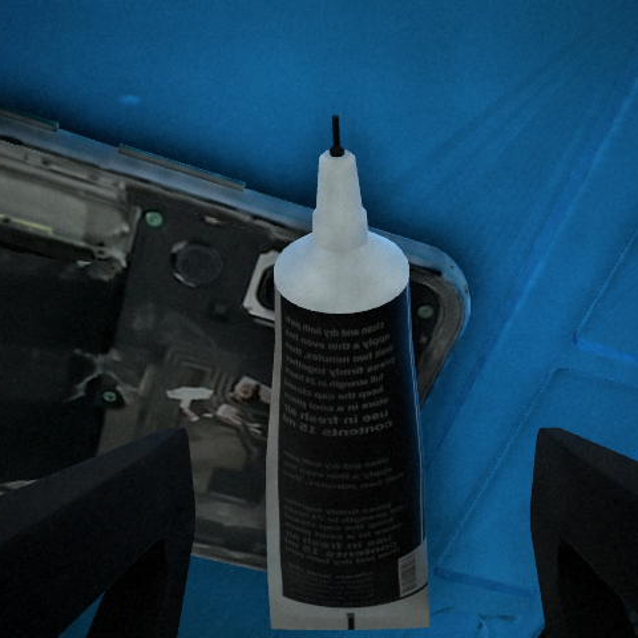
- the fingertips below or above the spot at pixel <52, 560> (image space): above
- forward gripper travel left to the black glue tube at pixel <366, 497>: 22 millimeters
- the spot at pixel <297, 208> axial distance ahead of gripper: 34 millimeters
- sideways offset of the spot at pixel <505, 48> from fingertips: 20 millimeters right
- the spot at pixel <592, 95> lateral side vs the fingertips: right
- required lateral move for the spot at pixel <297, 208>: left
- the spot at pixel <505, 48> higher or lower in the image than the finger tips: higher
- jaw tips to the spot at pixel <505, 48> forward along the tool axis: 34 millimeters
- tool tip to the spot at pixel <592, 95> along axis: 36 millimeters
